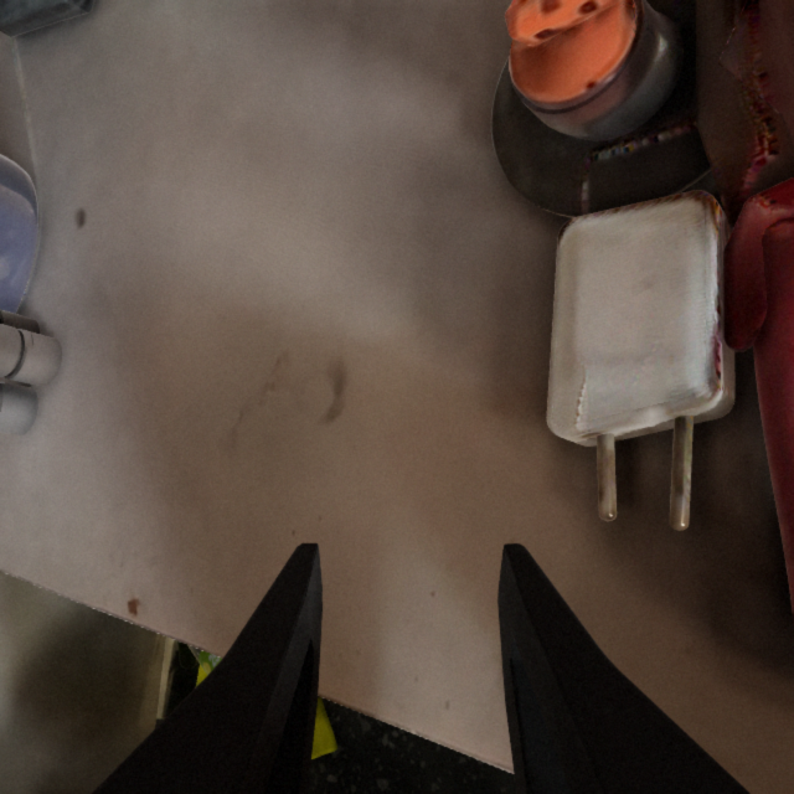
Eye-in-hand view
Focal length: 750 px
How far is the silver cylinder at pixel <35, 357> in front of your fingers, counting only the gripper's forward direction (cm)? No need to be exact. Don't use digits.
Twenty-three centimetres
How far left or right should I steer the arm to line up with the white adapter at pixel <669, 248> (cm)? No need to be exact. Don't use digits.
Right six centimetres
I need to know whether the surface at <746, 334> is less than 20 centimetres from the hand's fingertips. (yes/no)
Yes
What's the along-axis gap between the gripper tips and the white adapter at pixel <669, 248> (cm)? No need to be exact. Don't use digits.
Nine centimetres
